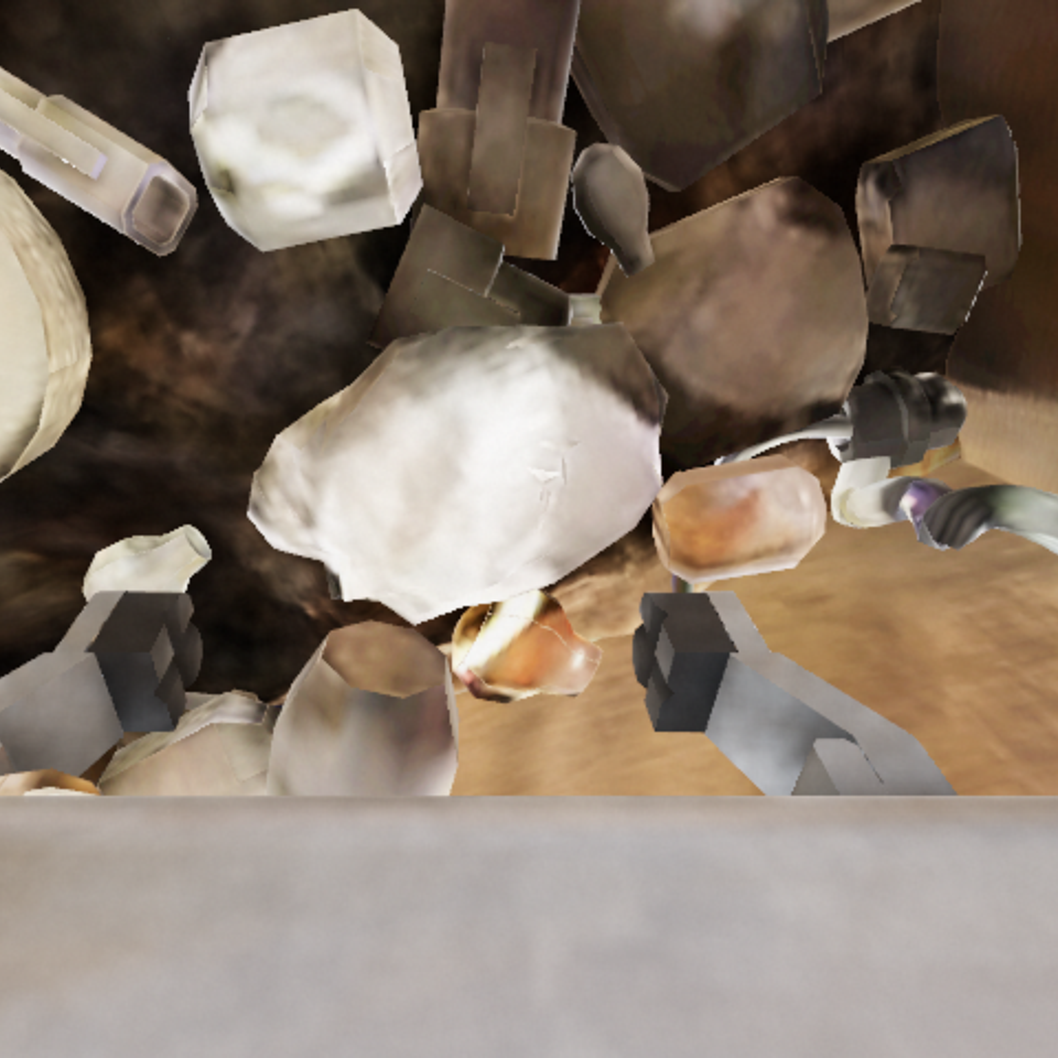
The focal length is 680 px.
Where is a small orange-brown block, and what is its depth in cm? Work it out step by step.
Position in the image: (702, 523)
Edge pixels: (730, 463), (748, 575)
Span in the image = √((748 − 730)² + (575 − 463)²) = 113 px
Actual span ≈ 3.4 cm
Distance = focal length × actual span ÷ span in the image = 680 × 3.4 ÷ 113 = 20.5 cm
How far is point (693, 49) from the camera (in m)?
0.116
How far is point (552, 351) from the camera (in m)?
0.122
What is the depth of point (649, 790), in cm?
17.3
